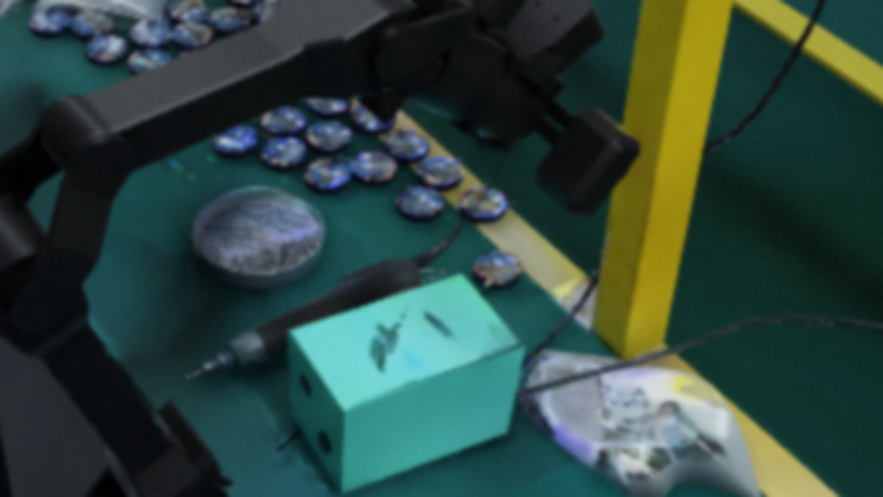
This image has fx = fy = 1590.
**Determine the physical width of the crumpled white plastic bag at pixel (625,443). No need to be exact. Use a full sentence.**
To fit around the crumpled white plastic bag at pixel (625,443), the fingers should spread 16 cm.

**I'm curious how wide the turquoise box at pixel (379,410) is. No need to be exact. Use a full sentence.**
The physical width of the turquoise box at pixel (379,410) comes out to 13 cm.

**How far off is the turquoise box at pixel (379,410) from whoever took this picture? No need to be exact. Use a full sentence.**
The z-distance from the camera to the turquoise box at pixel (379,410) is 119 cm.

**I'm curious how long the turquoise box at pixel (379,410) is. No need to be exact. Use a full sentence.**
Tip to tip, the turquoise box at pixel (379,410) measures about 20 cm.

